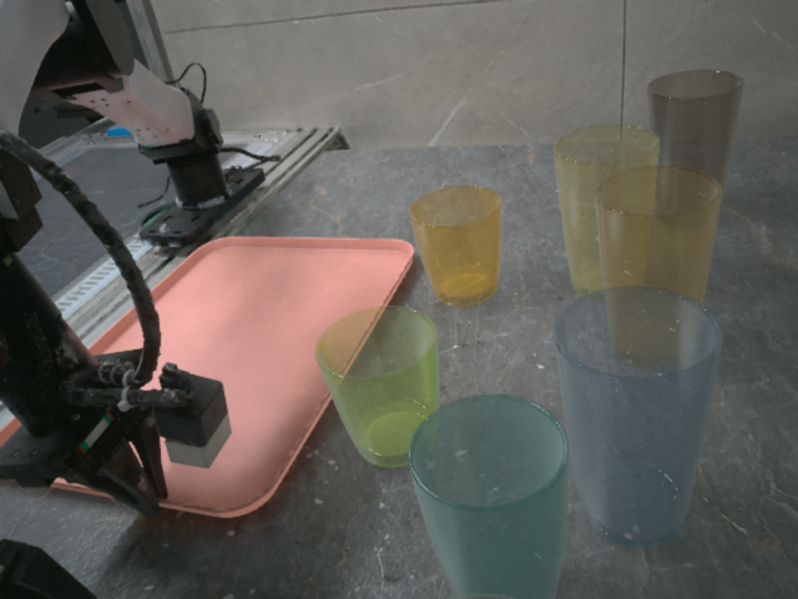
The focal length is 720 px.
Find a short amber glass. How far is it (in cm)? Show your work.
Location: (460, 257)
Opposite edges: (455, 186), (455, 306)
Size in the image = 306 - 186 = 120 px
Real size ≈ 11.6 cm
Depth = focal length · real size / size in the image = 720 · 11.6 / 120 = 69.6 cm
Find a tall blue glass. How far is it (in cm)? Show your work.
Location: (661, 361)
Opposite edges: (601, 535), (647, 287)
Size in the image = √((647 - 601)² + (535 - 287)²) = 252 px
Real size ≈ 15.1 cm
Depth = focal length · real size / size in the image = 720 · 15.1 / 252 = 43.1 cm
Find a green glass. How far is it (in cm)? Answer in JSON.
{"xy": [375, 378], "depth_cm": 45.5}
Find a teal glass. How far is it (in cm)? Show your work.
Location: (510, 549)
Opposite edges: (417, 496), (568, 496)
Size in the image = 568 - 417 = 151 px
Real size ≈ 7.3 cm
Depth = focal length · real size / size in the image = 720 · 7.3 / 151 = 34.8 cm
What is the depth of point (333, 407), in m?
0.582
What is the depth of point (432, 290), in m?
0.709
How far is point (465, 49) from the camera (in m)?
1.040
